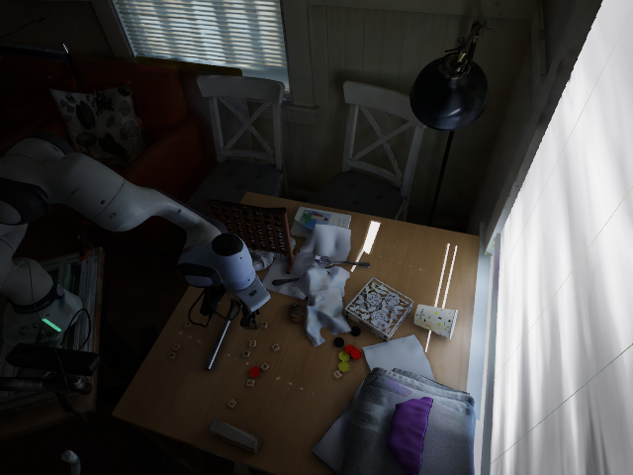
Quick sanity check: the crumpled napkin @ (328, 307) more than 3 metres out from the camera? no
Say the depth of the floor lamp @ (444, 96). Give it in m. 1.06
Can you tell me whether the stapler @ (236, 439) or the chair @ (253, 90) is closer to the camera? stapler
Work out which of point (448, 348) and point (100, 100) is closer to the camera. point (448, 348)
